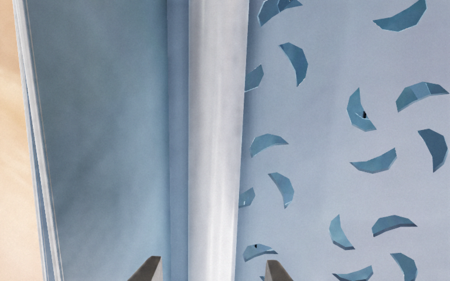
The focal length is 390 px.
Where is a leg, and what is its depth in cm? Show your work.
Pixel: (209, 258)
Endpoints: (188, 140), (241, 140)
Size in the image = 241 − 188 = 53 px
Physical size ≈ 1.6 cm
Distance = focal length × physical size / size in the image = 390 × 1.6 / 53 = 11.8 cm
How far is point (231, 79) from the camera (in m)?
0.10
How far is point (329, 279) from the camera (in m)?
0.13
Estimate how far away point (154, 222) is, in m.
0.13
